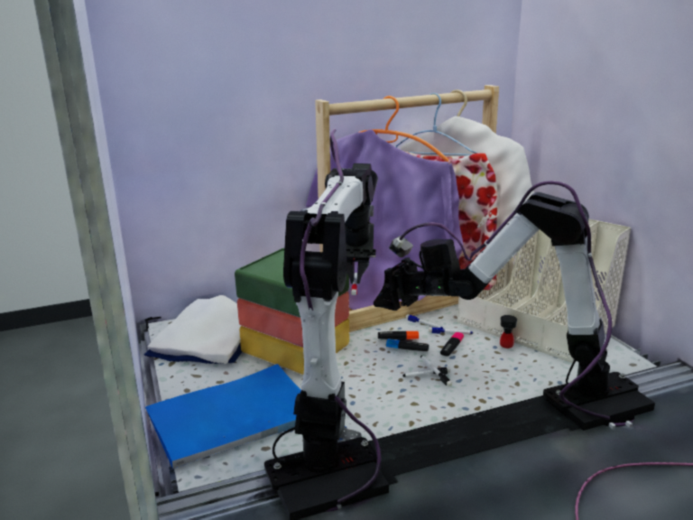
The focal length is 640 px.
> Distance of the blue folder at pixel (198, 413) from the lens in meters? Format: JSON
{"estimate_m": 1.32}
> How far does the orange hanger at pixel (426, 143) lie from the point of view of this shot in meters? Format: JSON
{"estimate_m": 1.62}
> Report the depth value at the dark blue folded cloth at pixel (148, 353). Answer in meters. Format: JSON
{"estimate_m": 1.57}
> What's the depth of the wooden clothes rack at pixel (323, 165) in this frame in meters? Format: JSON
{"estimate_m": 1.59}
